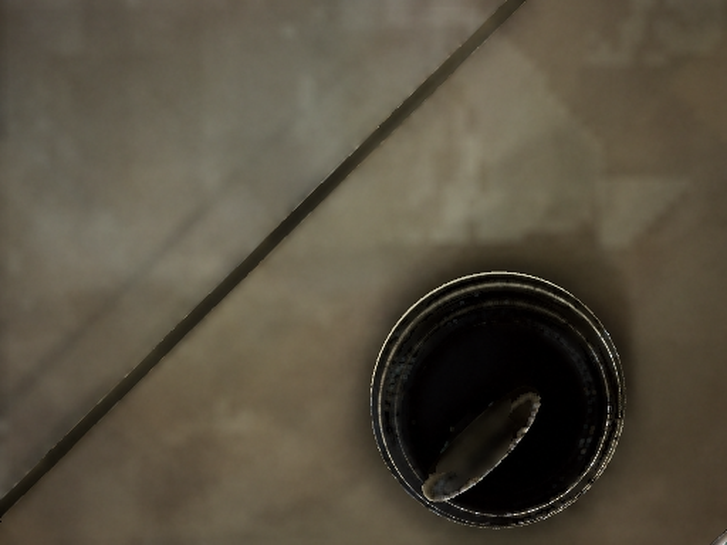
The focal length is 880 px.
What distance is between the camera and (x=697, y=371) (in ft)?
0.71

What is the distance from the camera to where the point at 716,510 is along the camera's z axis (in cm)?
21.9

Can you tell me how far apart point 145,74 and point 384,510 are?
0.12 meters

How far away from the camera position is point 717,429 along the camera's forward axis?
21.7 cm

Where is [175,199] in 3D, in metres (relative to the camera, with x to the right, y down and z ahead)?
(-0.046, -0.018, 0.213)

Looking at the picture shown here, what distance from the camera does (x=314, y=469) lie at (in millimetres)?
220

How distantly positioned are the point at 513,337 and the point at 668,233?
0.05m

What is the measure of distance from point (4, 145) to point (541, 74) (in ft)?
0.43

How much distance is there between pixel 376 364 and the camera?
8.31 inches

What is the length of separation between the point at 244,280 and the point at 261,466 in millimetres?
47

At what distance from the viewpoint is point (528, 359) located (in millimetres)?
206

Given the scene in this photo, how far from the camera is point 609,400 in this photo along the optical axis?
0.681ft

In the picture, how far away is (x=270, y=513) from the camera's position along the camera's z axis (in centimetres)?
22.1

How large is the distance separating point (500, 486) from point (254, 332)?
70mm

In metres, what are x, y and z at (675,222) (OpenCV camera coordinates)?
(0.076, -0.012, 0.213)

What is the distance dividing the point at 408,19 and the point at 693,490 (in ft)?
0.45

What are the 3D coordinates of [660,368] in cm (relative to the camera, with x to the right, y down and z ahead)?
(7.4, 2.4, 21.6)

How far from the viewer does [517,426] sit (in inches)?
7.56
